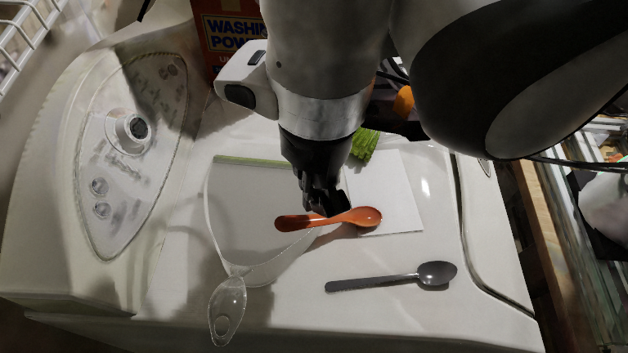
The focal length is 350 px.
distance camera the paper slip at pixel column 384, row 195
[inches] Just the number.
21.3
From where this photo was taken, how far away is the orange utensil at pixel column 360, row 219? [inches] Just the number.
20.2
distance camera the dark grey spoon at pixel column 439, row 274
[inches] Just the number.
18.7
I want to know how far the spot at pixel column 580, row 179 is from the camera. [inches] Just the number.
25.8
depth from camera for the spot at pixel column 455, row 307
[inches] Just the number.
18.0
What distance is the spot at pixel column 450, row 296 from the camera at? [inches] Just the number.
18.3
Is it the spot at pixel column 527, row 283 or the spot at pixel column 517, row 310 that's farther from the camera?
spot at pixel column 527, row 283
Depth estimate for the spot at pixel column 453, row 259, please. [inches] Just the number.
19.5
